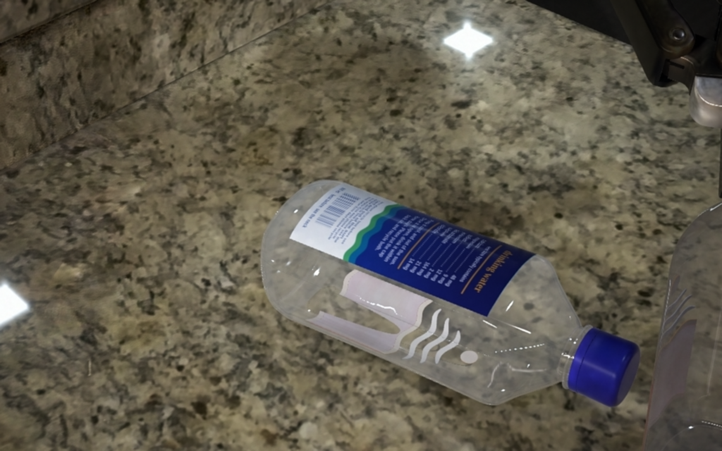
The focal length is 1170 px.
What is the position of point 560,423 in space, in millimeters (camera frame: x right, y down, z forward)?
(91, 91, 535)

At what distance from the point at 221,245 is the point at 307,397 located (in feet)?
0.404

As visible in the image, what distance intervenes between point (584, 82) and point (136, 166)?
287 millimetres

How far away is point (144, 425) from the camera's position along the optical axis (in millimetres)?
544

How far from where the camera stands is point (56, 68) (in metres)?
0.698

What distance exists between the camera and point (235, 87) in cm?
76.1

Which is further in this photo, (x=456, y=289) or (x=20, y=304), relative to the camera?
(x=20, y=304)

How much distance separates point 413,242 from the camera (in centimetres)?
53.6

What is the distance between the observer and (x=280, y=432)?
0.538 metres

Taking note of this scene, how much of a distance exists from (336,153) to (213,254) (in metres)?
0.110

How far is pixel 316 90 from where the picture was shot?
75.4 cm

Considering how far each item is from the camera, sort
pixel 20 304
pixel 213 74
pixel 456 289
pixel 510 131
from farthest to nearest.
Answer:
pixel 213 74 > pixel 510 131 > pixel 20 304 > pixel 456 289

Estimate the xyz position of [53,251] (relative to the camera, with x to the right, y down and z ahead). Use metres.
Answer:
(-0.168, 0.014, 0.642)

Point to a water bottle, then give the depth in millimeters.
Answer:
(505, 326), 503 millimeters

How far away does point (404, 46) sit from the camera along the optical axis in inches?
31.17

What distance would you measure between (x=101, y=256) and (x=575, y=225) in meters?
0.259

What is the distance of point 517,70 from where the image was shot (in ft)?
2.503

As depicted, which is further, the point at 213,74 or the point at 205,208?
the point at 213,74
